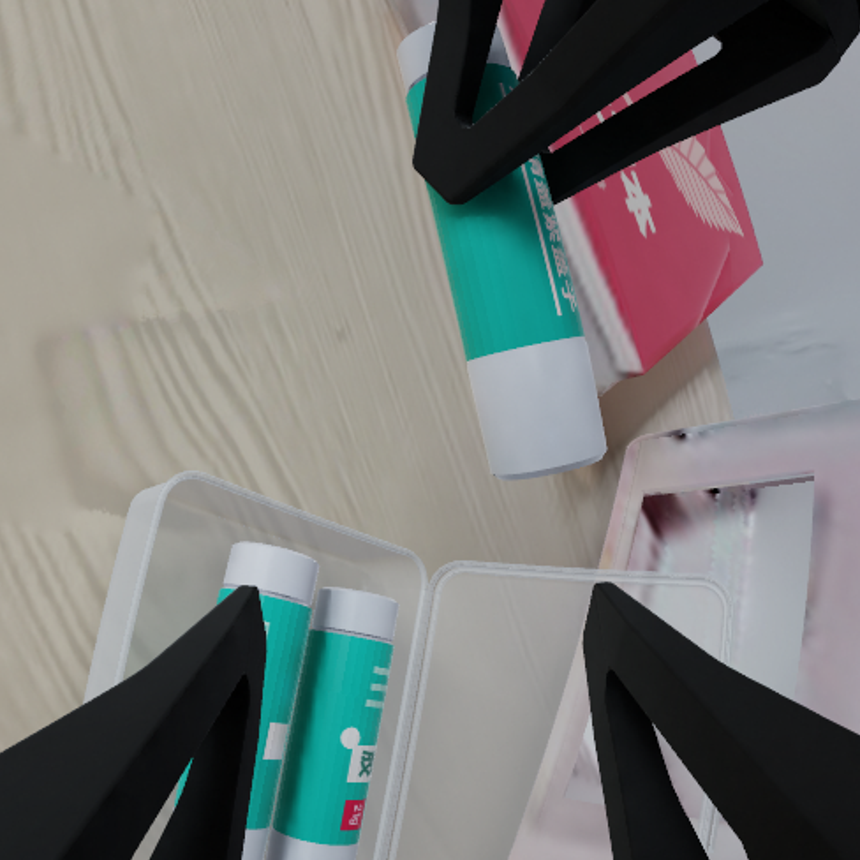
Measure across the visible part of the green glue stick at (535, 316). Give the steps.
True span ≈ 2.4 cm
Edges: (460, 333), (577, 307)
Apparent span = √((577 − 460)² + (333 − 307)²) = 120 px
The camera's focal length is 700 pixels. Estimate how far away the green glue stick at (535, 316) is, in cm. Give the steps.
Depth = focal length × true span ÷ apparent span = 700 × 2.4 ÷ 120 = 14.0 cm
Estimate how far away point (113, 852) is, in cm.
5.1
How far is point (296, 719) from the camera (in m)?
0.179
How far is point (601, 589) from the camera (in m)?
0.104
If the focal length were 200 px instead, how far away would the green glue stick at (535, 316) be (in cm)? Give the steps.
Depth = focal length × true span ÷ apparent span = 200 × 2.4 ÷ 120 = 4.0 cm
